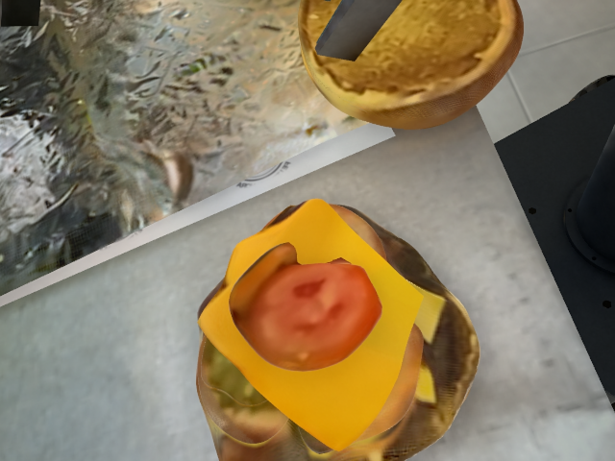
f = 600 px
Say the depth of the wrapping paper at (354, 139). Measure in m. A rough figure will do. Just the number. 0.33
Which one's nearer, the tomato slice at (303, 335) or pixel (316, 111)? tomato slice at (303, 335)
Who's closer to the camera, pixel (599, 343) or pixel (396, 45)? pixel (396, 45)
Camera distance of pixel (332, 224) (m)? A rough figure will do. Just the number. 0.25
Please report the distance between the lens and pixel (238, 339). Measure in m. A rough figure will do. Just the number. 0.24
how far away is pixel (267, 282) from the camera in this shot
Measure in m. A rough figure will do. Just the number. 0.24
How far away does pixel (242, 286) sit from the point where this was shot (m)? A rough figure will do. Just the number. 0.24
